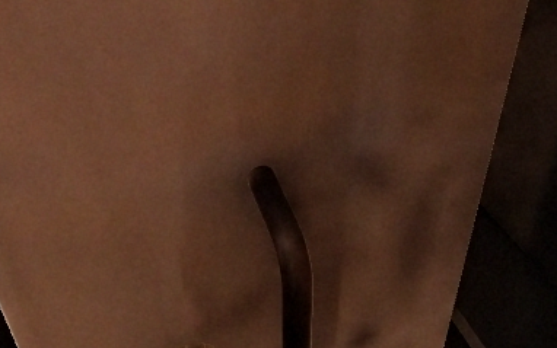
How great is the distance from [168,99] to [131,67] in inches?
0.43

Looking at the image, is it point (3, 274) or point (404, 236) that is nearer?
point (3, 274)

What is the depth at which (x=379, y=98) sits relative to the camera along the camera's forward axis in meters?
0.145

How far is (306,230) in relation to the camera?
0.544 feet

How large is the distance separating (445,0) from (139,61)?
7.1cm

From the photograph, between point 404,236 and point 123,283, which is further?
point 404,236

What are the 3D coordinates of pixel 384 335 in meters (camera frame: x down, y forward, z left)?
(0.057, 0.211, -0.038)

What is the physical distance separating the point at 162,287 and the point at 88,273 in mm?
21

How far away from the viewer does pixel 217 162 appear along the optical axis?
0.466 ft

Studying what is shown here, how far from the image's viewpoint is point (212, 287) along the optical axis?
0.550ft

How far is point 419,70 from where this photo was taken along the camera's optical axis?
14.4 centimetres

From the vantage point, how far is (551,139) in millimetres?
446

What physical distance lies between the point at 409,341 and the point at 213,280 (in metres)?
0.090

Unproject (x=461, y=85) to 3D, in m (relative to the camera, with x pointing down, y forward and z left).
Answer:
(-0.023, 0.151, -0.048)

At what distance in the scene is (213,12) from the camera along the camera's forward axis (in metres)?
0.119

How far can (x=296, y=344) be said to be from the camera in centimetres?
14.1

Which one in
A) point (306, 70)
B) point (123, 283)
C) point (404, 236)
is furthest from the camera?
point (404, 236)

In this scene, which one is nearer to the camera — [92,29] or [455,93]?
[92,29]

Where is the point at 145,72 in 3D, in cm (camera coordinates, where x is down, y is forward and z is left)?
(-2.1, 12.2, 2.8)

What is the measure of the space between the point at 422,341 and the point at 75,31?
6.64 inches

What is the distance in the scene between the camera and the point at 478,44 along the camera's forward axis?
14.5 centimetres

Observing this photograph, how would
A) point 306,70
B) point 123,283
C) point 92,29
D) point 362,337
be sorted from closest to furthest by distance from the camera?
point 92,29
point 306,70
point 123,283
point 362,337
